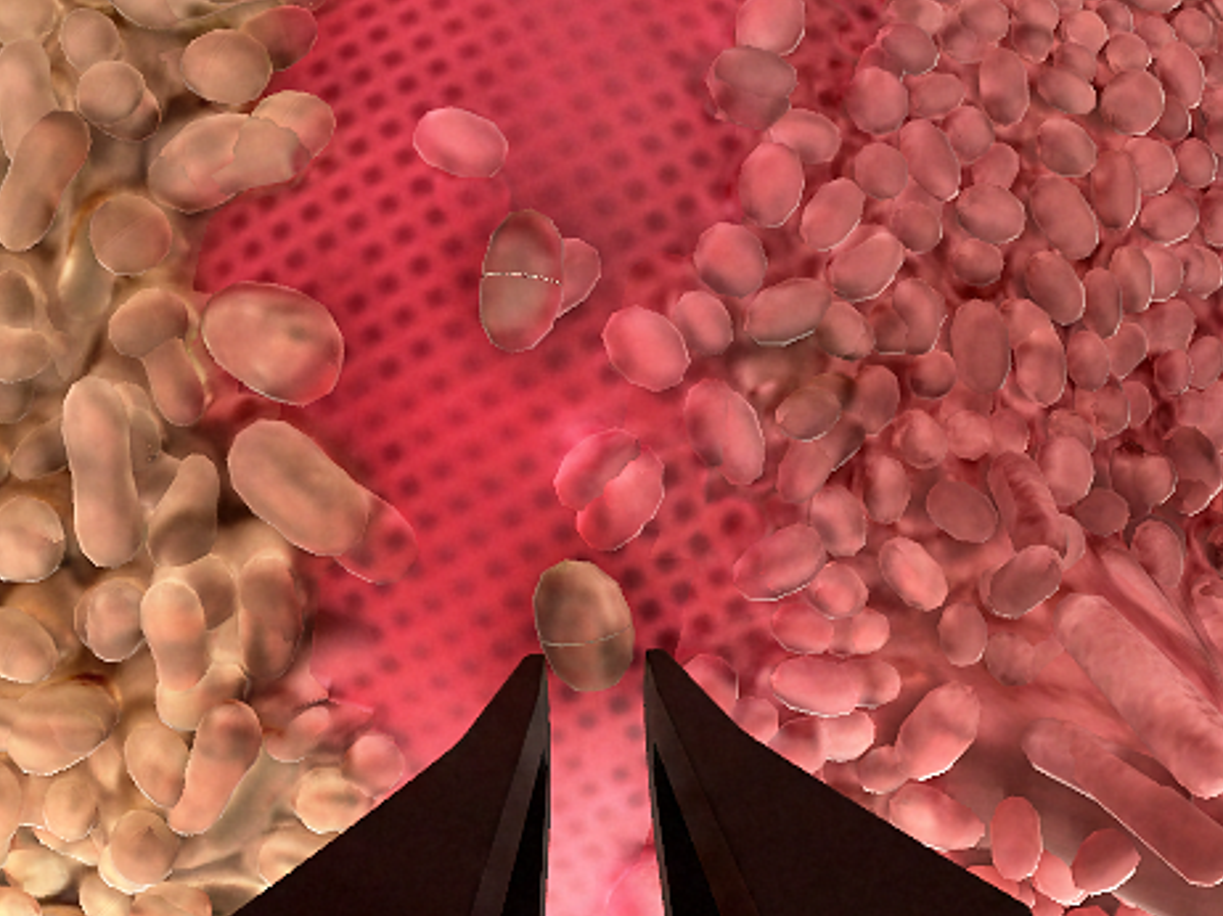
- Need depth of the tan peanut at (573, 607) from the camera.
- 10 cm.
